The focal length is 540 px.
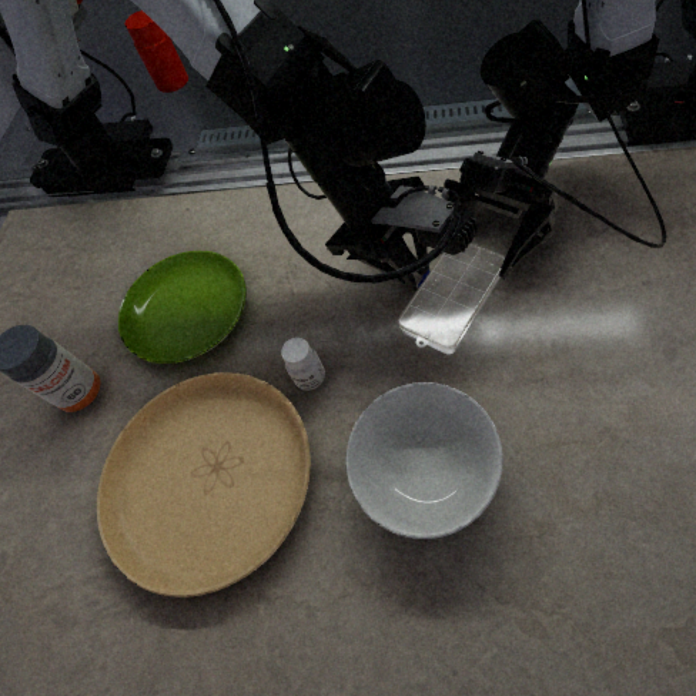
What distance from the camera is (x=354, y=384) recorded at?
557 millimetres

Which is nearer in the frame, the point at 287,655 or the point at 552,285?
the point at 287,655

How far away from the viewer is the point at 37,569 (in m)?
0.529

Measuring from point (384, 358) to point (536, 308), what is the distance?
0.553 ft

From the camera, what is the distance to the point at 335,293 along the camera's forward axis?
2.016 ft

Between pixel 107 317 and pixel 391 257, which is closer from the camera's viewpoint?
pixel 391 257

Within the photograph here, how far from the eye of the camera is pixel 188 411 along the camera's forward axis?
57.2 cm

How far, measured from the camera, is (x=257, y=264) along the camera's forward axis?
0.655m

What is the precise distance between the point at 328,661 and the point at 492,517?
0.175 metres

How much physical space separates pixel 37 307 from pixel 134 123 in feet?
1.041

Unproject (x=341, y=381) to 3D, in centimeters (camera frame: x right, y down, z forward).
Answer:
(-0.6, 3.3, 56.1)

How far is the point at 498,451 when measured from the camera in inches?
17.17

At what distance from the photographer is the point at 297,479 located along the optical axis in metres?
0.515

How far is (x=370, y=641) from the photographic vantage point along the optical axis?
0.450 m

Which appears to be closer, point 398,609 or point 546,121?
point 398,609

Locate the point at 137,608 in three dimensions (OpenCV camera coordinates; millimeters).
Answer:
(-182, 225, 496)

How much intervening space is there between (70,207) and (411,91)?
559 mm
